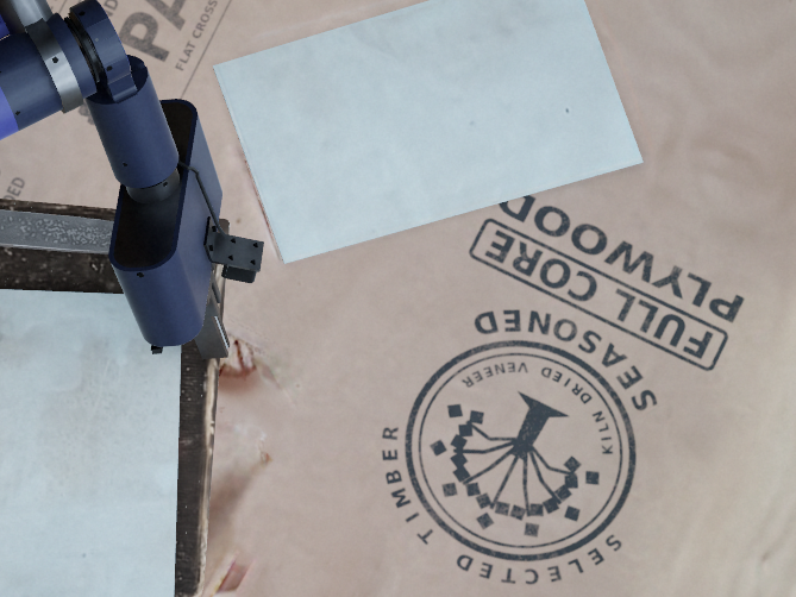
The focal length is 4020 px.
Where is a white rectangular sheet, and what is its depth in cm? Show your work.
Pixel: (503, 54)
Edge pixels: (249, 167), (605, 60)
Apparent span = √((605 − 249)² + (167 − 60)²) = 372 px
Physical span ≈ 33.1 cm
Depth = focal length × physical span / apparent span = 4020 × 33.1 / 372 = 357.7 cm
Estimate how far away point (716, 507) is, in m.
3.399
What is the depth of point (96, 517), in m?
2.862
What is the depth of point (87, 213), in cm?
296.1
